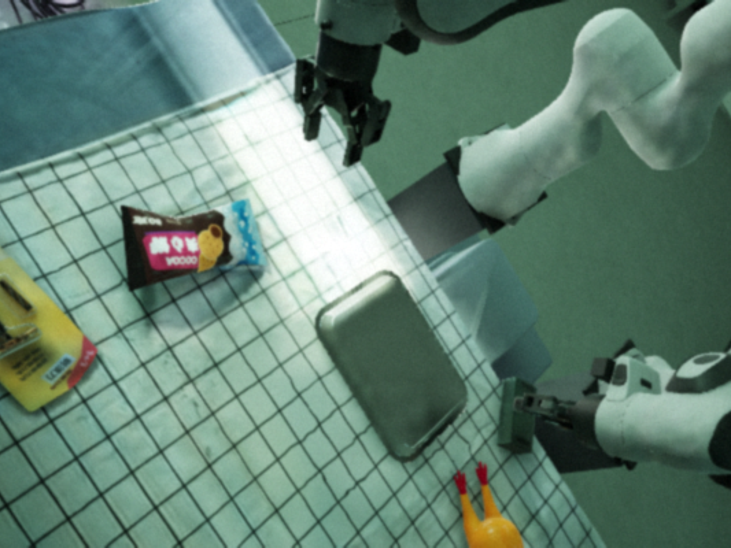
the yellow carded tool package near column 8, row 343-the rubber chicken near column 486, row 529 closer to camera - The yellow carded tool package.
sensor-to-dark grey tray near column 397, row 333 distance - 100.0 cm.
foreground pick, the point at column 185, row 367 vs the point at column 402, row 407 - The point at column 185, row 367.
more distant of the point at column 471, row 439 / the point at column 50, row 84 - The point at column 471, row 439.
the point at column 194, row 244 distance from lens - 83.9 cm.
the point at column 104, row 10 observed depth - 92.1 cm.
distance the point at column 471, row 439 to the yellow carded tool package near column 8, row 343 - 65.5 cm.
